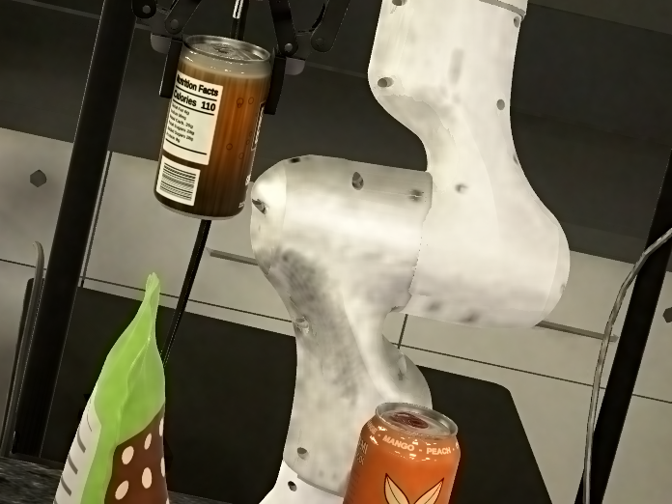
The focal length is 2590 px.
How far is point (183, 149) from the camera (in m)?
1.570
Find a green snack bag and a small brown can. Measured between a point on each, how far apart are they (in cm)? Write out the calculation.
Green snack bag: at (124, 467), depth ~ 159.6 cm
Small brown can: at (210, 80), depth ~ 155.6 cm
Gap across the image ~ 24.4 cm
Depth gap = 159.6 - 155.6 = 4.0 cm
Straight-line distance = sqrt(gap across the image**2 + depth gap**2) = sqrt(24.4**2 + 4.0**2) = 24.7 cm
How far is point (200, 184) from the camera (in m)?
1.572
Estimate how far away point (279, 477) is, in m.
2.072
